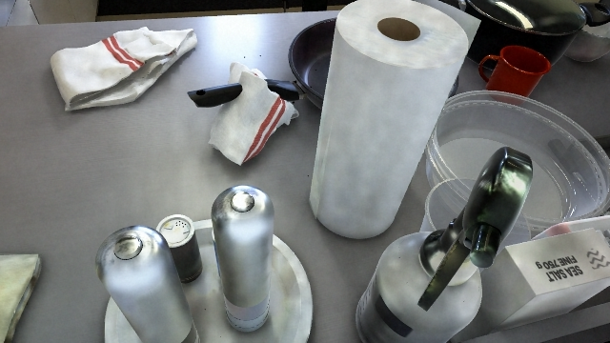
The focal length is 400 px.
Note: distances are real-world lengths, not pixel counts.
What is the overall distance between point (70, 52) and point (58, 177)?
28.0 cm

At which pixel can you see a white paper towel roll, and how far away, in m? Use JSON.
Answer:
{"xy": [404, 63], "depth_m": 0.343}

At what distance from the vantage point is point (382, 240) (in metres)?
0.554

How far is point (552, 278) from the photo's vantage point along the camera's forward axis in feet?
1.126

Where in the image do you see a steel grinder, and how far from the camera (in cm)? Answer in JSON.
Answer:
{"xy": [119, 263], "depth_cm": 26.8}

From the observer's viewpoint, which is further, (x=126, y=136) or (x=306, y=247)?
(x=126, y=136)

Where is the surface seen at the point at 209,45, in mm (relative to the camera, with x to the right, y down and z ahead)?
(-196, -258, 819)

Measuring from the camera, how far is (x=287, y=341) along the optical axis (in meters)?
0.445

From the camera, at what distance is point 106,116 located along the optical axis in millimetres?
661

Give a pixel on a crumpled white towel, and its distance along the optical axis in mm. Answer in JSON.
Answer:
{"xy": [251, 123], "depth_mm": 614}

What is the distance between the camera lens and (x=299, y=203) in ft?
1.911

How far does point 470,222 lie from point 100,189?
0.511 meters

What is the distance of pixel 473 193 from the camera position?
249 millimetres

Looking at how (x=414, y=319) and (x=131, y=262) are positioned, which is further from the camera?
(x=414, y=319)

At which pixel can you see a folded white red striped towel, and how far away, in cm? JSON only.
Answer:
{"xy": [81, 83], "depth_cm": 67.7}

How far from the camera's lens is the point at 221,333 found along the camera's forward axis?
0.453 meters

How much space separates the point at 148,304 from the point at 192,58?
59.6 cm

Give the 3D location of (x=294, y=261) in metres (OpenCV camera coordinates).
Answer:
(-0.014, 0.112, 0.501)

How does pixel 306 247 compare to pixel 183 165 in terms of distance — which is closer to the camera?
pixel 306 247

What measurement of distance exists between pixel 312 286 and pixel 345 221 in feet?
0.304

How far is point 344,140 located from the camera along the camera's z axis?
0.428 metres
